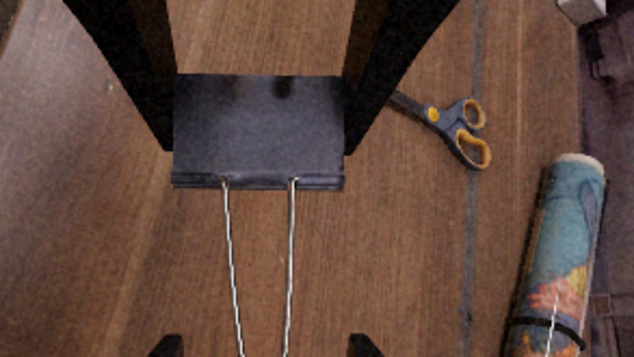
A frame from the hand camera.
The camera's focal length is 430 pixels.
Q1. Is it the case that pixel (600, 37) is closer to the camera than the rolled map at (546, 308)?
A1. No

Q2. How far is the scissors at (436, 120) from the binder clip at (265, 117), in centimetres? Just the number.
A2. 37.7

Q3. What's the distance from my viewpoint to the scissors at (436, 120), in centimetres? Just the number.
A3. 47.6

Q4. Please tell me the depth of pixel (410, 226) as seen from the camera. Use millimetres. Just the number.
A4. 446

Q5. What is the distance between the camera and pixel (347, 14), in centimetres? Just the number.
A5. 42.9

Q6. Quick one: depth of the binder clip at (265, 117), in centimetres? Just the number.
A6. 12.5

